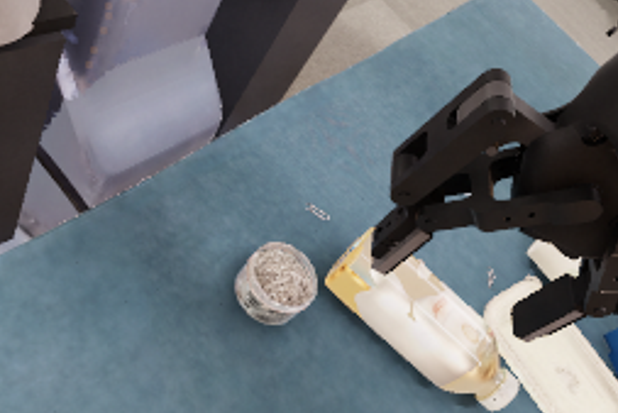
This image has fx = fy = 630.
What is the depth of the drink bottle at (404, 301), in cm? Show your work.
True size ≈ 17.5 cm
Edges: (348, 249), (498, 388)
Apparent size = √((498 − 348)² + (388 − 249)²) = 205 px
Depth = focal length × true size / apparent size = 630 × 17.5 / 205 = 53.8 cm
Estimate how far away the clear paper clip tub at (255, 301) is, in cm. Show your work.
True size ≈ 7.0 cm
Edges: (246, 312), (305, 254)
Apparent size = √((305 − 246)² + (312 − 254)²) = 83 px
Depth = focal length × true size / apparent size = 630 × 7.0 / 83 = 53.1 cm
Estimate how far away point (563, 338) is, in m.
0.671
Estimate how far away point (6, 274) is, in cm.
43.1
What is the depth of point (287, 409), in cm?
47.7
